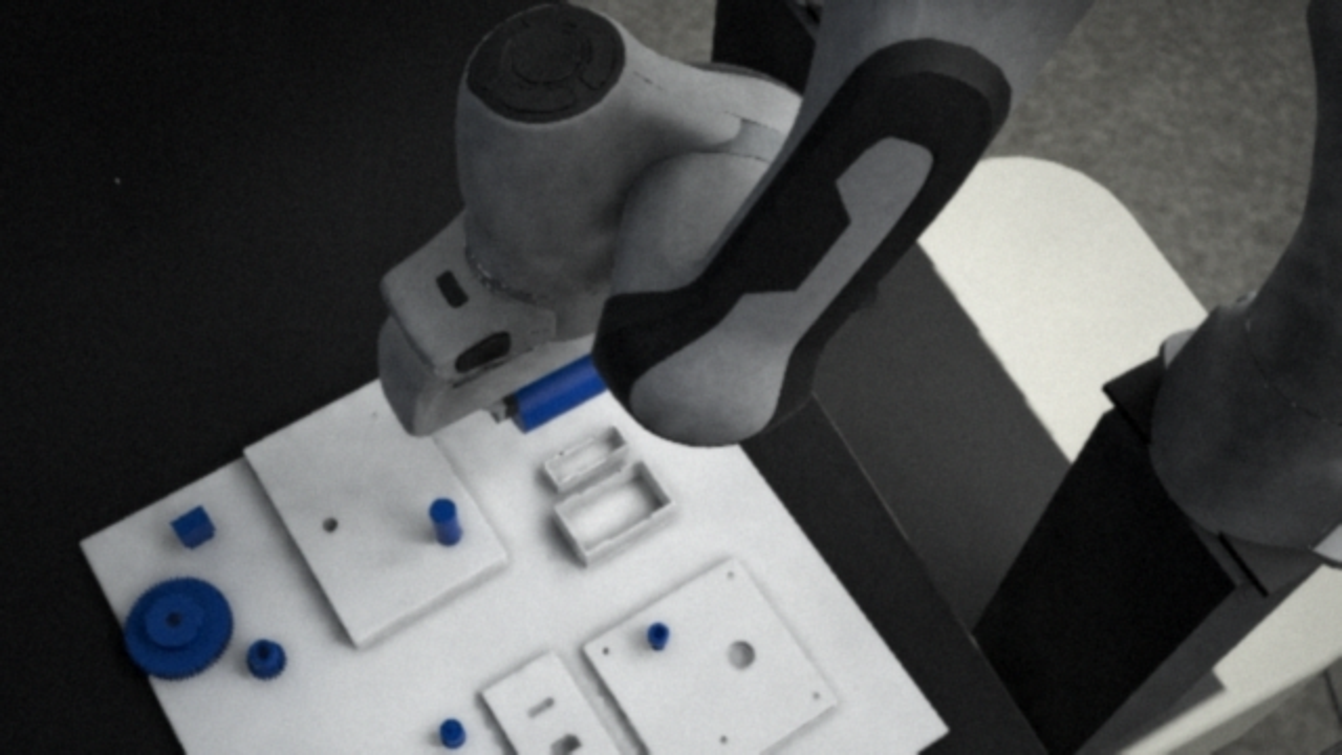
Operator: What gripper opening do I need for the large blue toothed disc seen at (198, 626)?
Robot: around 6.2 cm
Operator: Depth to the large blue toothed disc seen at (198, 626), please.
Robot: around 92.5 cm
